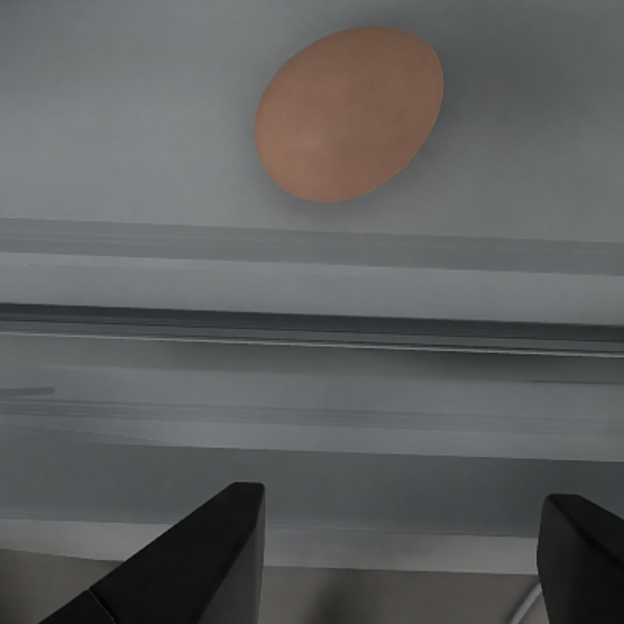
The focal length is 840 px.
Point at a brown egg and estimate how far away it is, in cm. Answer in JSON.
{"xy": [323, 103], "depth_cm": 21.3}
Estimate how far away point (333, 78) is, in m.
0.21
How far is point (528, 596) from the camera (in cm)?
88.9
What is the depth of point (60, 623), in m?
0.07
